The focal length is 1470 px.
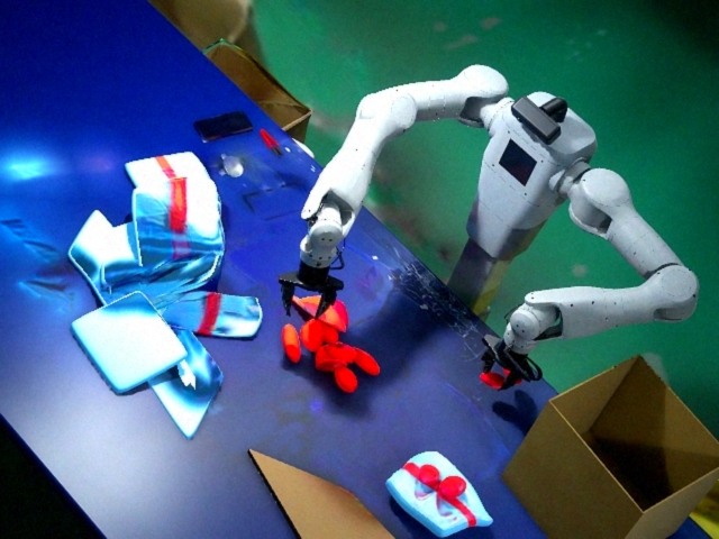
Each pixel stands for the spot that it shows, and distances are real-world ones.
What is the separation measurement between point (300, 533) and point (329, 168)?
797mm

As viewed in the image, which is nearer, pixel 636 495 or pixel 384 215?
pixel 636 495

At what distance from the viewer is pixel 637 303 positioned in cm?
323.0

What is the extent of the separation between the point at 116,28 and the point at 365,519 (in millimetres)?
1636

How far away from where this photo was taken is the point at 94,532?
300.1 centimetres

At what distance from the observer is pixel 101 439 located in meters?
3.146

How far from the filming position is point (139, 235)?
11.363 ft

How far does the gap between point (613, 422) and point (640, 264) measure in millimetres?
417

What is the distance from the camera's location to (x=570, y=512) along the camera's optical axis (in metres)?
3.214

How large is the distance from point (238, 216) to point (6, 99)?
66.9 cm

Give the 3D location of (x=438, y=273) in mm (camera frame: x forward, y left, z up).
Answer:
(4848, -261, -13)

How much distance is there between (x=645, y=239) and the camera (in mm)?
3285

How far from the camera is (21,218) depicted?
349.8 centimetres

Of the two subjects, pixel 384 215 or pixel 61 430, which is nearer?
pixel 61 430

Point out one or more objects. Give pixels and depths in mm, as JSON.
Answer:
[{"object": "brown cardboard box", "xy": [598, 463], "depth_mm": 3096}, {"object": "light blue flat packet", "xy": [176, 377], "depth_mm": 3310}, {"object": "black flat slab", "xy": [223, 129], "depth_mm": 3887}]

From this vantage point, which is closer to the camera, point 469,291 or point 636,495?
point 636,495

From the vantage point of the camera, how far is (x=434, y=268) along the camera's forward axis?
4.856 meters

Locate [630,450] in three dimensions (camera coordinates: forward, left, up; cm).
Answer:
(345.0, -63.7, -42.6)
